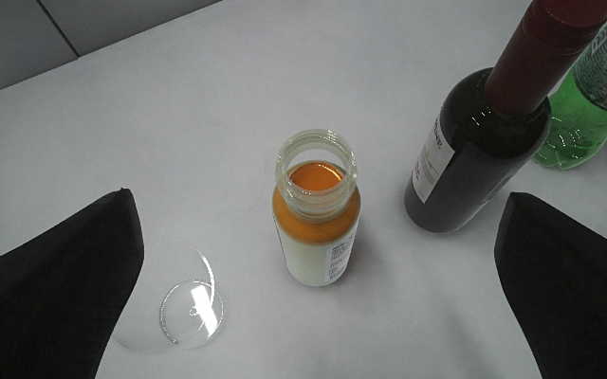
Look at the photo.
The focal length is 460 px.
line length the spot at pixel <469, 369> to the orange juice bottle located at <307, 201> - 22.8 cm
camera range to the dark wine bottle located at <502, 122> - 24.3 cm
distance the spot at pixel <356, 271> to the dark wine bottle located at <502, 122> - 18.5 cm
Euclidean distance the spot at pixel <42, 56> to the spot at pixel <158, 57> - 11.1 cm
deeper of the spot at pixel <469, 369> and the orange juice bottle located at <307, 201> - the spot at pixel <469, 369>
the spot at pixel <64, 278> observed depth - 9.0 cm
